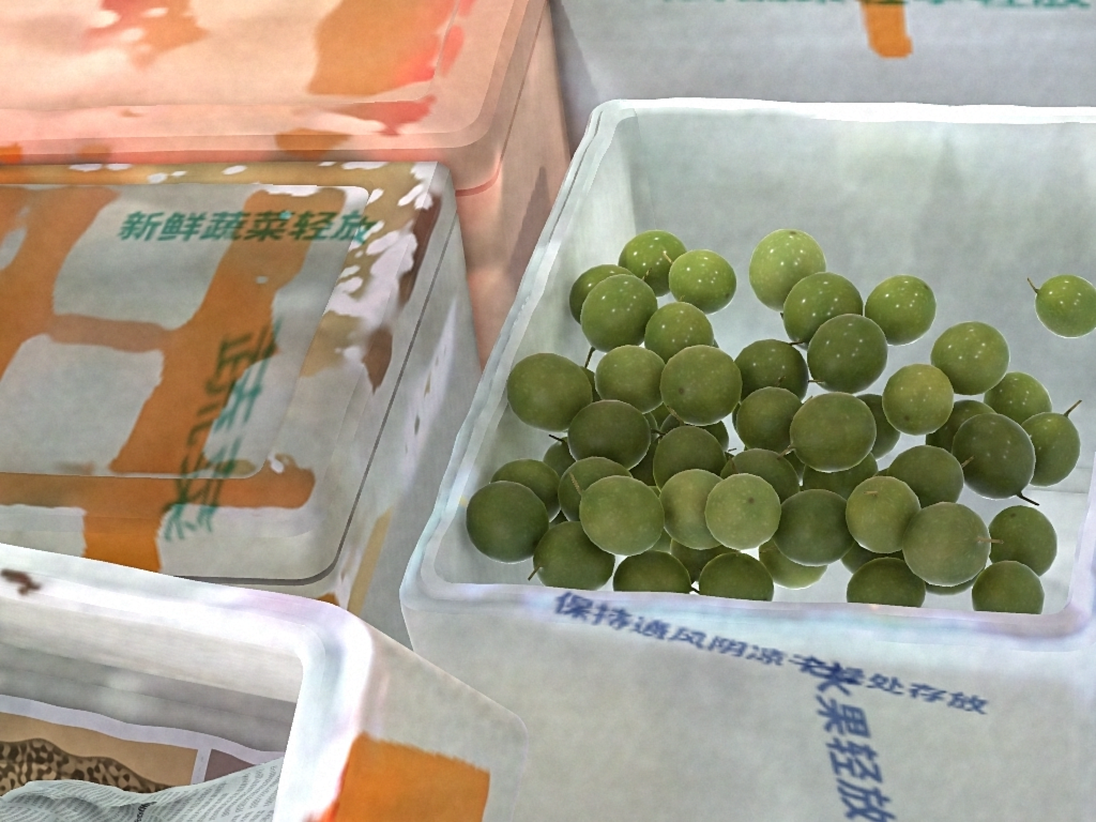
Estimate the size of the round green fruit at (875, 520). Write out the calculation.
Actual size ≈ 5.0 cm
Opposite edges: (863, 546), (896, 478)
Size in pixels = √((896 − 863)² + (546 − 478)²) = 76 px
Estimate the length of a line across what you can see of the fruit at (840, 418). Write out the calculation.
Actual size ≈ 40.1 cm
Opposite edges: (507, 398), (1078, 433)
Size in pixels = √((1078 − 507)² + (433 − 398)²) = 572 px
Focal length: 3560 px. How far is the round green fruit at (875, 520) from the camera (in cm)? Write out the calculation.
Depth = focal length × actual size ÷ size in pixels = 3560 × 5.0 ÷ 76 = 234.2 cm
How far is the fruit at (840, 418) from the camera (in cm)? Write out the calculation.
Depth = focal length × actual size ÷ size in pixels = 3560 × 40.1 ÷ 572 = 249.6 cm
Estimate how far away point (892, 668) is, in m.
2.301
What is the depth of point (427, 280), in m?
2.590
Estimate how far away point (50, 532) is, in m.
2.367
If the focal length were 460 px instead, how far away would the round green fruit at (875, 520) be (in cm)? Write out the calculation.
Depth = focal length × actual size ÷ size in pixels = 460 × 5.0 ÷ 76 = 30.3 cm
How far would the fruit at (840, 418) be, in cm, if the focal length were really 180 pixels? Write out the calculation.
Depth = focal length × actual size ÷ size in pixels = 180 × 40.1 ÷ 572 = 12.6 cm
